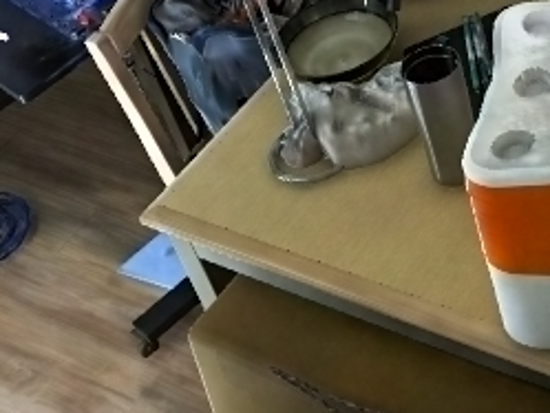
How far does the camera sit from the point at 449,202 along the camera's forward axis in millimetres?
1836

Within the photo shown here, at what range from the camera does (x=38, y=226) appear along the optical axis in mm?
3293

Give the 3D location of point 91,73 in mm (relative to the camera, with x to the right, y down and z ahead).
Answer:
(-496, -359, 3694)

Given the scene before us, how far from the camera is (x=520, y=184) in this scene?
1.416 metres

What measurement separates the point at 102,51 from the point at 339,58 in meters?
0.384

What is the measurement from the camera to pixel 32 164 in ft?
11.414

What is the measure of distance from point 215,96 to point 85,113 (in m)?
1.399

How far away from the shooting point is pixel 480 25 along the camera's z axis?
6.745 feet

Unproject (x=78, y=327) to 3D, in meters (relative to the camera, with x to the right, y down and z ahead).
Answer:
(-0.431, 0.267, 3.001)

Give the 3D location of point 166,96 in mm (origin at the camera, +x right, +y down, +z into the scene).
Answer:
(-206, -210, 2596)

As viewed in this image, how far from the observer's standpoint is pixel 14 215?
10.994 feet

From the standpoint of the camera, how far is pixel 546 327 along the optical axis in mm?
1572

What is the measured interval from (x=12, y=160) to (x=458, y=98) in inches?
78.10

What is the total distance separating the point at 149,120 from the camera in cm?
227.6

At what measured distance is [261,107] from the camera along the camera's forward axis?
6.899 feet
